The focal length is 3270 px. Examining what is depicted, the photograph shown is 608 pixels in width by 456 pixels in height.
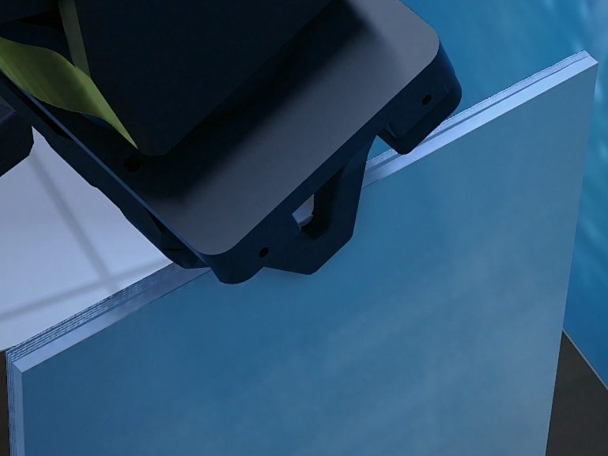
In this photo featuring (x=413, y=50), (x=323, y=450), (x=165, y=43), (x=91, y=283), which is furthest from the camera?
(x=91, y=283)

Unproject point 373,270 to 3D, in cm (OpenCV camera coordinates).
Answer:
(1.6, 1.0, 77.2)

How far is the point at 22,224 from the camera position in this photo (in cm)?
224.3

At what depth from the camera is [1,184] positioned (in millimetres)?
2273

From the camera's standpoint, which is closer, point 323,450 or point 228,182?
point 228,182

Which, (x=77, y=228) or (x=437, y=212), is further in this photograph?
(x=77, y=228)

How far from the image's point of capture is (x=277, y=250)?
0.651 metres

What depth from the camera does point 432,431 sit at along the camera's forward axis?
32.95 inches

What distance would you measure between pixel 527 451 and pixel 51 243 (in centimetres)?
137.2

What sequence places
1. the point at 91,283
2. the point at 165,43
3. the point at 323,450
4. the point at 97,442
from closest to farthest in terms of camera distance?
1. the point at 165,43
2. the point at 97,442
3. the point at 323,450
4. the point at 91,283

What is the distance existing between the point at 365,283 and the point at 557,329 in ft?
0.301

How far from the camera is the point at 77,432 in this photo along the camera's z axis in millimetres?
731

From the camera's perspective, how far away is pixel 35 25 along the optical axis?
617mm

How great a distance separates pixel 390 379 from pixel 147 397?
88 millimetres

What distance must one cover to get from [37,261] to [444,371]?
141.1 cm

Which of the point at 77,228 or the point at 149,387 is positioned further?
the point at 77,228

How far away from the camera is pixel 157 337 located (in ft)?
2.393

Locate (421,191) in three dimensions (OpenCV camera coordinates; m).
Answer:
(0.028, -0.009, 0.765)

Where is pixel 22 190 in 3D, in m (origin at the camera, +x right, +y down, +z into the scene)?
(-0.195, -0.026, 2.269)

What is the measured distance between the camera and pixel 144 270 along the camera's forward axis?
220.8 centimetres

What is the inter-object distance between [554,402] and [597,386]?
16 millimetres

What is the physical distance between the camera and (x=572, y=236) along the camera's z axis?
32.45 inches

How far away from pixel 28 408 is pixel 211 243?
0.090 m
